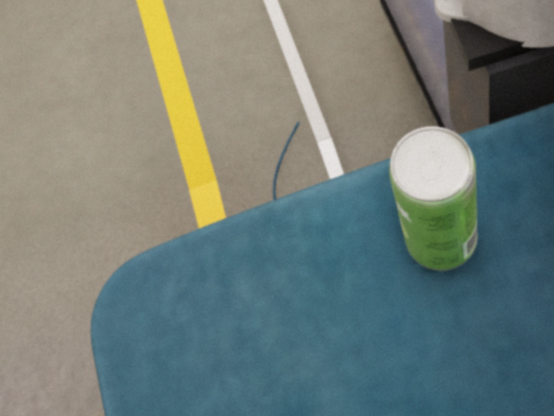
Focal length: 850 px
Pixel (272, 364) and the green drink can at pixel (448, 191) are 22.0 centimetres apart.
In this photo, of pixel (272, 364) and the green drink can at pixel (448, 191), the more distant one is pixel (272, 364).
Of the pair pixel (342, 351) and pixel (182, 89), the one farther out is pixel (182, 89).
The depth of pixel (273, 278) is 71.1 centimetres.
The range from the camera to pixel (115, 293) is 73.6 centimetres.
